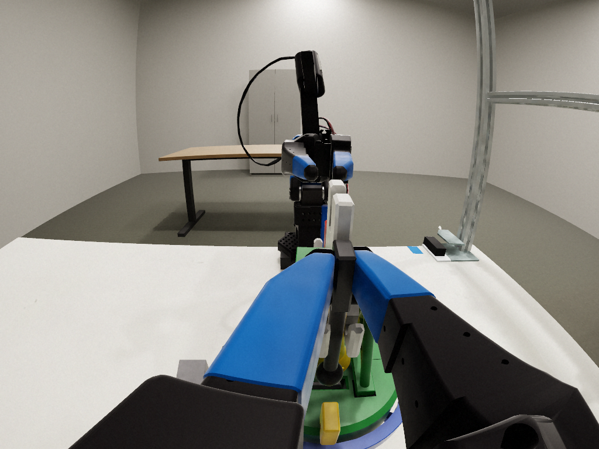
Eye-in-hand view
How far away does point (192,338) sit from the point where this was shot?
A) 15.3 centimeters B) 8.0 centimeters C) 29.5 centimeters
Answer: C
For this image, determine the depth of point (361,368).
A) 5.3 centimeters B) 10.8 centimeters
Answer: B
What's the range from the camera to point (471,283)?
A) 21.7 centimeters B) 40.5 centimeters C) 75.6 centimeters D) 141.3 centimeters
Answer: B
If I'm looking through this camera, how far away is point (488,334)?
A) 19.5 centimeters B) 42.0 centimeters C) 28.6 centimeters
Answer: C
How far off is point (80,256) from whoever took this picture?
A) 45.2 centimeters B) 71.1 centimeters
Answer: A
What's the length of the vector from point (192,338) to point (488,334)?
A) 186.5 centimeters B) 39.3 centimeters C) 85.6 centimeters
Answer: B
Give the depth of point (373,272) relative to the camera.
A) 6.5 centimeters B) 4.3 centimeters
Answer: A
